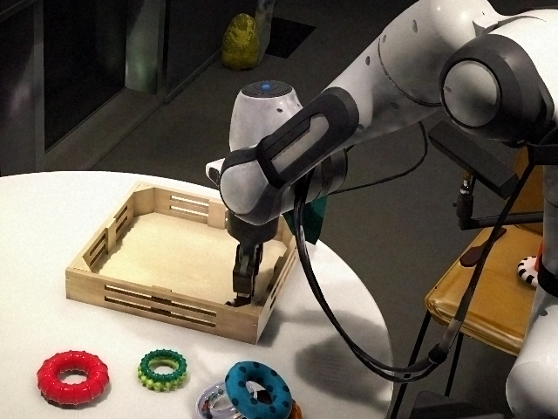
- the green plastic ring @ (144, 360) z distance from camera (metres): 1.46
- the blue donut toy @ (248, 371) depth estimate (metres): 1.39
- the red donut toy @ (79, 395) span across (metres): 0.09
- the green plastic ring @ (144, 360)_width (metres): 0.07
- the red donut toy @ (79, 395) depth from viewpoint (metres): 1.40
- distance from camera to the lime green donut toy @ (172, 384) (metres): 1.45
